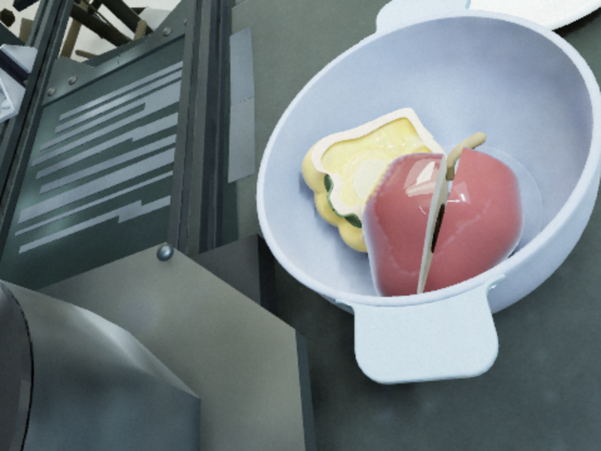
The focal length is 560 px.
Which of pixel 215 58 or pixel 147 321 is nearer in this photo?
pixel 147 321

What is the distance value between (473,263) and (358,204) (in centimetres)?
5.6

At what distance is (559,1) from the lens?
259mm

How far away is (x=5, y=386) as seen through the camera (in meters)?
0.140

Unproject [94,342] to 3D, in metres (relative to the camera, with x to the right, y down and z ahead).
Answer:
(-0.063, 0.036, 0.173)

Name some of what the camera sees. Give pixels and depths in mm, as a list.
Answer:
- red toy food (471, 244): 175 mm

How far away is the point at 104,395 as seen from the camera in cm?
16.0

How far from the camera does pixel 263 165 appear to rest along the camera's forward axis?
0.216m

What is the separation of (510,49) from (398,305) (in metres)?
0.111

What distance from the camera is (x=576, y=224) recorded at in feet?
0.530

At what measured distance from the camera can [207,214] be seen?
0.280 meters

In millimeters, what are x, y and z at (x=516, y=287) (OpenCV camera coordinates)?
(63, 18, 164)

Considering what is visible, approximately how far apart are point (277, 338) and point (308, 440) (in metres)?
0.037

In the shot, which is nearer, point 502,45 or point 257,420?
point 257,420

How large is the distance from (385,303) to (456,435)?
61 millimetres

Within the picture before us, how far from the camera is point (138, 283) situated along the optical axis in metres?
0.247

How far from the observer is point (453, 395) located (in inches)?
7.70

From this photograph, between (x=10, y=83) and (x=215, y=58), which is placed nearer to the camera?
(x=215, y=58)
